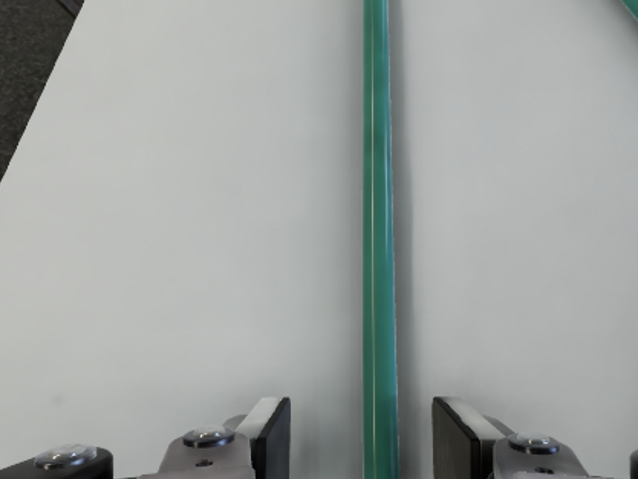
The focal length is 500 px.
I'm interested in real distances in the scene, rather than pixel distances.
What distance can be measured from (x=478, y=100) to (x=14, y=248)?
5.94 inches

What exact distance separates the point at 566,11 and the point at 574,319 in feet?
0.371

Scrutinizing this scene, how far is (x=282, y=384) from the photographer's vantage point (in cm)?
13.1

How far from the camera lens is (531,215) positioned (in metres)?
0.146

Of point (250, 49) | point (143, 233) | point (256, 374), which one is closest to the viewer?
point (256, 374)

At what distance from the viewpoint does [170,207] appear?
0.156 meters

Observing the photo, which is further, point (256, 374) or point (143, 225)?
point (143, 225)

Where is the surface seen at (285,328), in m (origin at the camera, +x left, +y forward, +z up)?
(0.009, 0.138, -0.025)

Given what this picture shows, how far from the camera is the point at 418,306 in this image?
13.7 centimetres

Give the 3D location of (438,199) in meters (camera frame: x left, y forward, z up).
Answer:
(-0.036, 0.151, 0.012)

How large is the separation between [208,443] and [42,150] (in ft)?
0.440

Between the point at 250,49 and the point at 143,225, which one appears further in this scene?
the point at 250,49

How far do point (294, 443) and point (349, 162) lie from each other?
8.4 centimetres

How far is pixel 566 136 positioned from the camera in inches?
6.15

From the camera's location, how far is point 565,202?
0.147 meters

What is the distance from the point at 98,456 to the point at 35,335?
0.086m

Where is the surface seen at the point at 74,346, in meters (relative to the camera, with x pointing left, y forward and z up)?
(0.067, 0.140, -0.030)

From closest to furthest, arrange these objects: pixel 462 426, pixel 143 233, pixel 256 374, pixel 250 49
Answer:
1. pixel 462 426
2. pixel 256 374
3. pixel 143 233
4. pixel 250 49

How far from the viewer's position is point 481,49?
173mm

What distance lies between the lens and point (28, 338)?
0.142 meters

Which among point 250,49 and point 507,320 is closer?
point 507,320

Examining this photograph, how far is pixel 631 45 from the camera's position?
16.9cm

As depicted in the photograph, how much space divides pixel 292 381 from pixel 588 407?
0.253ft
